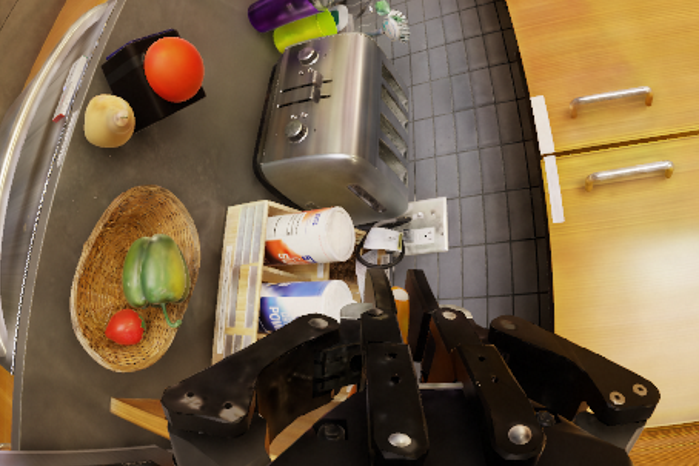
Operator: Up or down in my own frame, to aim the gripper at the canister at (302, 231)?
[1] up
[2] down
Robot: 2
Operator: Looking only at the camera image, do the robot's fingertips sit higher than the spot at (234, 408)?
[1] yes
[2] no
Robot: 1
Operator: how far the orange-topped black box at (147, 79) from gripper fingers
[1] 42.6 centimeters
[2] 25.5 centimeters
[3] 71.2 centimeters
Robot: 1
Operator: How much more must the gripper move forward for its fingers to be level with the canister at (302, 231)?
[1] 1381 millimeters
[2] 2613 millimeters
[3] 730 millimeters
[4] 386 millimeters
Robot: 4
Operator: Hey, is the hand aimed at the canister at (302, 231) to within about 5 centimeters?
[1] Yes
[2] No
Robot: 2
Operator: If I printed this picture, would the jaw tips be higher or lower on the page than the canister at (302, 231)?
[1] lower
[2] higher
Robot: 1
